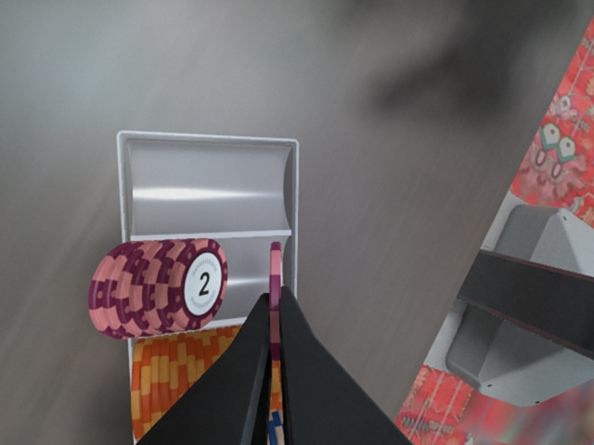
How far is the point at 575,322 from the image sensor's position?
0.536 m

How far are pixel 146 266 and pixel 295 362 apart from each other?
3.38 inches

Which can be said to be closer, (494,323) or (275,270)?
(275,270)

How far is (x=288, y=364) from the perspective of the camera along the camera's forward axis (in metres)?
0.065

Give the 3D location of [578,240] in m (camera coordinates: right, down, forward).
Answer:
(0.641, 0.041, 0.771)

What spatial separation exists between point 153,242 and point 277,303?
68 millimetres

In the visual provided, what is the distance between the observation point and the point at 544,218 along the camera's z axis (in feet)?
2.637

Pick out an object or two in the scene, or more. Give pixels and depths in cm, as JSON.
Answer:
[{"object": "poker chip", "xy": [135, 315], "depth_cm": 12.6}]

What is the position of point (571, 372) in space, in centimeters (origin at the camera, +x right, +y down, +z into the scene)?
(60.9, 33.3, 75.3)

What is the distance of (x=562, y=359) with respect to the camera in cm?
71.7

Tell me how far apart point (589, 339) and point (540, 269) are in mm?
139

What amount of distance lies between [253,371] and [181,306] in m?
0.076

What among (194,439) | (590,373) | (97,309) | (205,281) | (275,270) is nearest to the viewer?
(194,439)

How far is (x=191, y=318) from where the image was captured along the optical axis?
5.53 inches

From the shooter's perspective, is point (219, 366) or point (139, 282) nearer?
point (219, 366)

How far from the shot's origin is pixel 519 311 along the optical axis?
61.9 cm

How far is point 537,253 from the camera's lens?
78.7 centimetres

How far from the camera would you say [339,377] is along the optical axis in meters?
0.061
